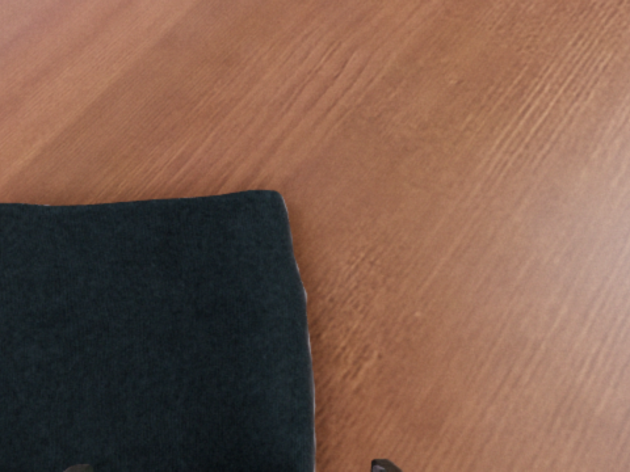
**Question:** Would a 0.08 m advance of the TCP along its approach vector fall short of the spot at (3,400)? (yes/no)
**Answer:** no

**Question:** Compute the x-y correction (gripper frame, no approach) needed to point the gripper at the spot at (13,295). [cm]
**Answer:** To center the spot at (13,295) on the tool axis, the gripper moves 7.7 cm to the left and 1.4 cm up.

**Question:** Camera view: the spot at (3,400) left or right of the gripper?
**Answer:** For the spot at (3,400), it's left.

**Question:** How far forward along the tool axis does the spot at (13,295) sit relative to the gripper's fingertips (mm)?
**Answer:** About 65 mm.

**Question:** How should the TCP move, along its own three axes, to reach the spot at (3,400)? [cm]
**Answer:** You'd move 7.2 cm to the left, 1.1 cm down and 4.3 cm forward.

